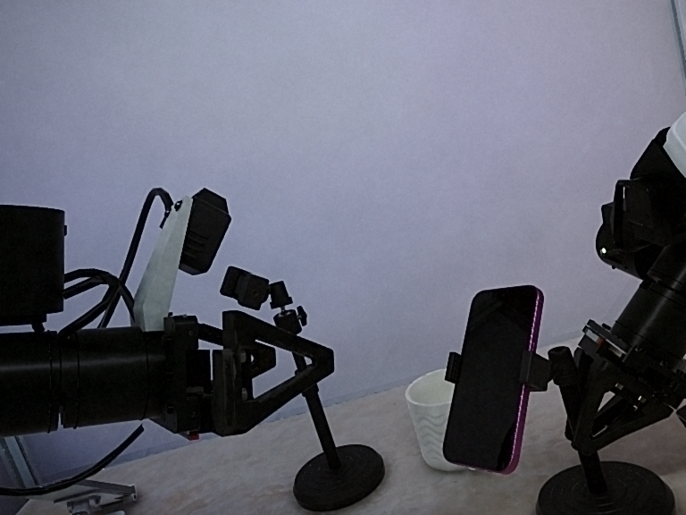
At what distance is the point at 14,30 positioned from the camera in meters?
0.871

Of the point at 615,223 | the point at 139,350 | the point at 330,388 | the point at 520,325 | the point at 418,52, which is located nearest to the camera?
the point at 139,350

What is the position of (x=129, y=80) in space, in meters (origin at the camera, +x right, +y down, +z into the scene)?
(-0.324, -0.268, 0.881)

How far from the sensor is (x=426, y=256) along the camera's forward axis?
92.1 cm

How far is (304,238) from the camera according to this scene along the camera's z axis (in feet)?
3.020

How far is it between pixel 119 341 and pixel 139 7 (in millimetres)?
693

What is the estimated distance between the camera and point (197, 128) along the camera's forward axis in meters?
0.892

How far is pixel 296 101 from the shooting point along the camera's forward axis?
0.882 metres

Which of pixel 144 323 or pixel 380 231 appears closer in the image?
pixel 144 323

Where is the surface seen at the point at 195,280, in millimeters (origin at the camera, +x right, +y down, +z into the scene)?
(-239, 37, 937)

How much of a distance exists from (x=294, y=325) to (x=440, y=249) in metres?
0.344

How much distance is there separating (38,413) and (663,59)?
0.923 m

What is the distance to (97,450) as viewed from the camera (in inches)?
39.30

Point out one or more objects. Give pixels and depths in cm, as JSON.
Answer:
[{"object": "purple phone", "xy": [482, 384], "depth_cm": 46.2}, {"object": "tall black phone stand", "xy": [351, 483], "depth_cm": 66.4}, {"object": "folding stand", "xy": [76, 501], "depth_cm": 75.9}]

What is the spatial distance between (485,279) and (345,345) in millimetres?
250

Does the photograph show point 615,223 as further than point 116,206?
No

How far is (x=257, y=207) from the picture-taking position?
35.95 inches

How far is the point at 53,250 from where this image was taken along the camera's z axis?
320 millimetres
